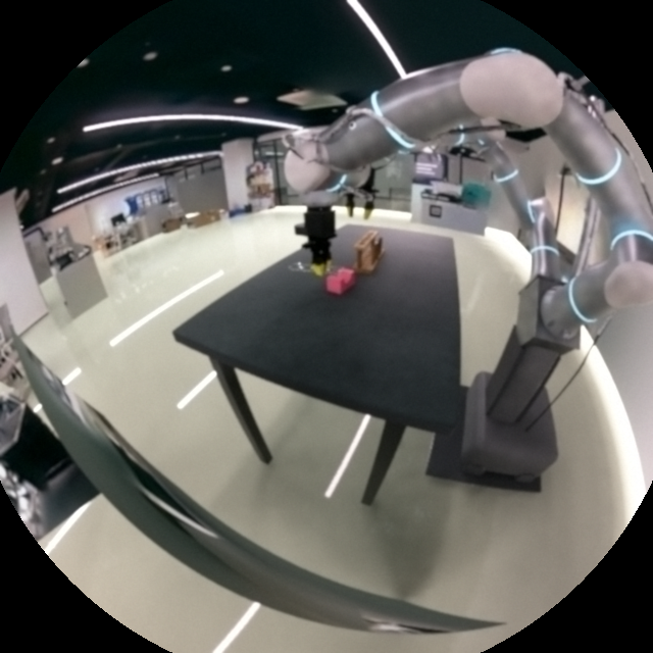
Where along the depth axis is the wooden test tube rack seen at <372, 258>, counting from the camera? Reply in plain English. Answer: The camera is separated from the wooden test tube rack seen at <372, 258> by 0.78 m.
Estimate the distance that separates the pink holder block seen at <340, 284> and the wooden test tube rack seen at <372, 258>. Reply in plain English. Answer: Measured point to point, the pink holder block seen at <340, 284> and the wooden test tube rack seen at <372, 258> are 0.21 m apart.
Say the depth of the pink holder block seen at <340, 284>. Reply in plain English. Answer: The z-distance from the camera to the pink holder block seen at <340, 284> is 0.65 m.
